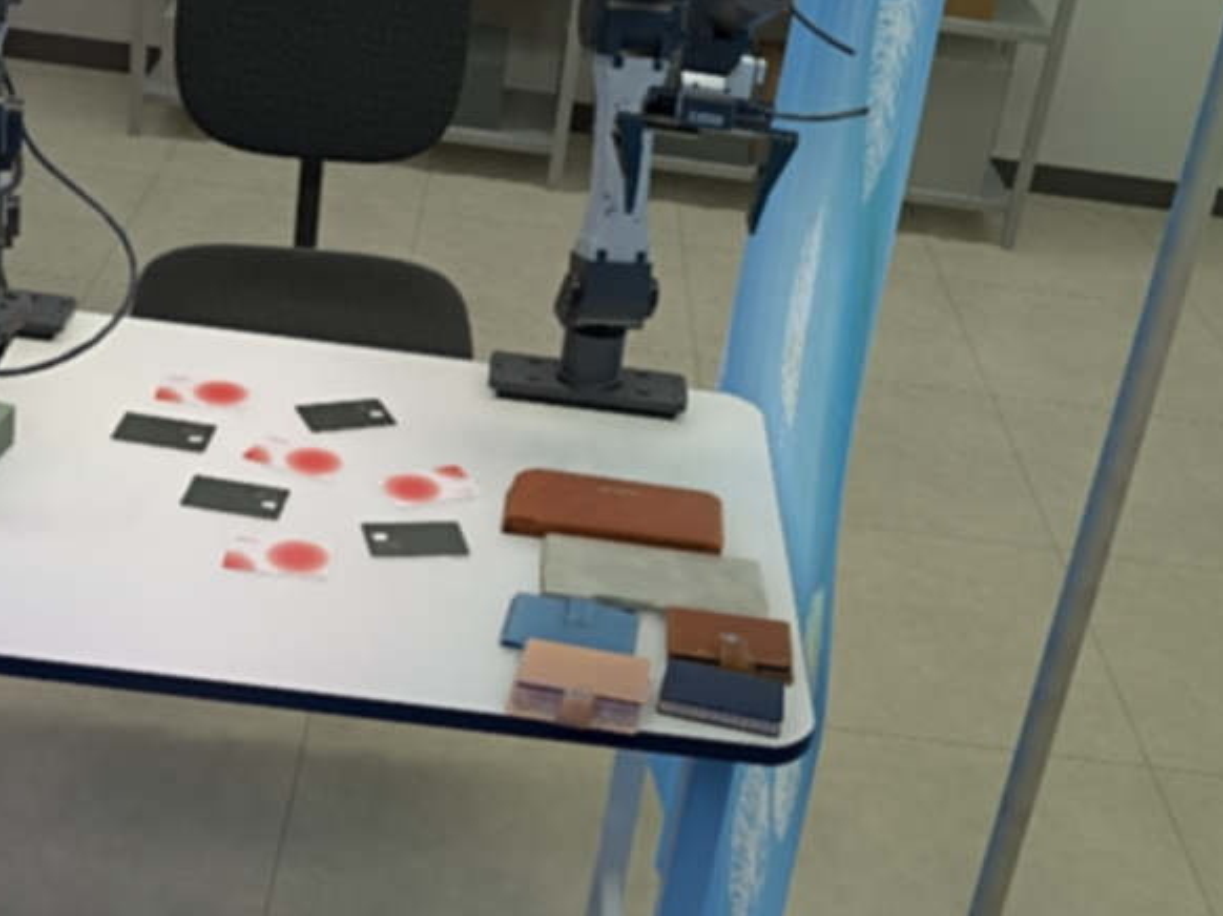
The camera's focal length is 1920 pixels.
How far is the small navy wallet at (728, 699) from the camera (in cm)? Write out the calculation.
Actual span: about 9.4 cm
Edges: (662, 685), (783, 711)
Apparent span = sqrt((783 - 662)^2 + (711 - 685)^2) = 124 px
Distance = focal length * actual span / apparent span = 1920 * 9.4 / 124 = 145.5 cm
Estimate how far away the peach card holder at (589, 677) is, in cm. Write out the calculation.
Actual span: about 10.1 cm
Edges: (515, 676), (648, 699)
Apparent span = sqrt((648 - 515)^2 + (699 - 676)^2) = 135 px
Distance = focal length * actual span / apparent span = 1920 * 10.1 / 135 = 143.6 cm
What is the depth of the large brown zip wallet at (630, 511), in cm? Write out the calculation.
Actual span: about 19.5 cm
Edges: (504, 500), (722, 520)
Apparent span = sqrt((722 - 504)^2 + (520 - 500)^2) = 219 px
Distance = focal length * actual span / apparent span = 1920 * 19.5 / 219 = 171.0 cm
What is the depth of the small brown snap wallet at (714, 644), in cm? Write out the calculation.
Actual span: about 10.1 cm
Edges: (666, 638), (791, 654)
Apparent span = sqrt((791 - 666)^2 + (654 - 638)^2) = 126 px
Distance = focal length * actual span / apparent span = 1920 * 10.1 / 126 = 153.9 cm
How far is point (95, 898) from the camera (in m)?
2.25
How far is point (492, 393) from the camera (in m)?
1.91
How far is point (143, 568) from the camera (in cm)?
155.0
